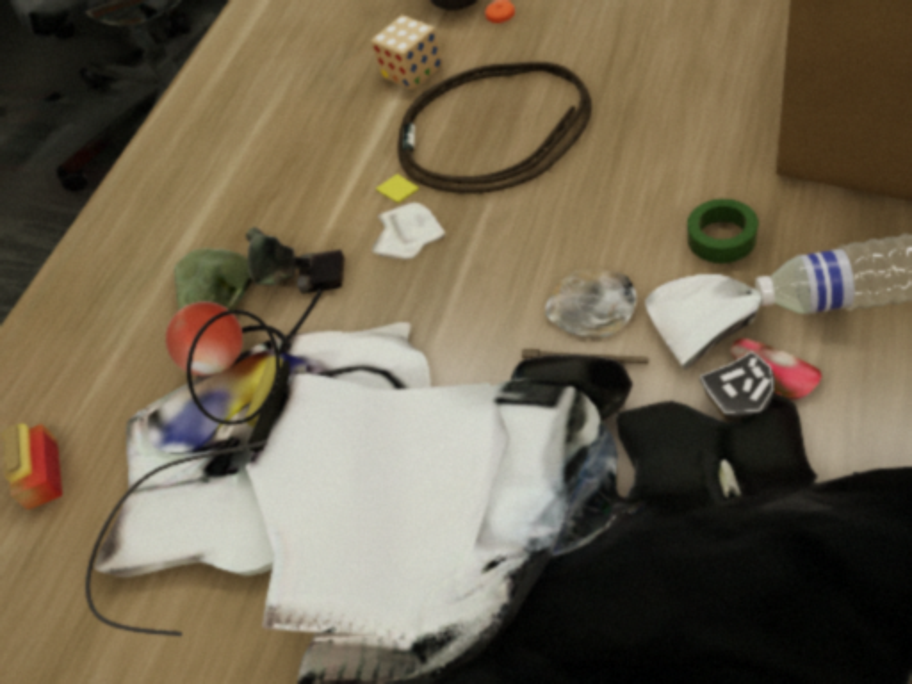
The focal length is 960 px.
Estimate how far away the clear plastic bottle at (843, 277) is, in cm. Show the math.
Real size ≈ 5.7 cm
Edge pixels: (838, 245), (849, 309)
Apparent size = √((849 − 838)² + (309 − 245)²) = 65 px
Depth = focal length × real size ÷ apparent size = 960 × 5.7 ÷ 65 = 84.2 cm
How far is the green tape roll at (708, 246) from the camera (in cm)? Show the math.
Real size ≈ 6.3 cm
Edge pixels: (687, 231), (757, 231)
Apparent size = 757 − 687 = 70 px
Depth = focal length × real size ÷ apparent size = 960 × 6.3 ÷ 70 = 86.4 cm
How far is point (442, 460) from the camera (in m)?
0.78
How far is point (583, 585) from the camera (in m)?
0.68
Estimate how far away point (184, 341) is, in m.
0.89
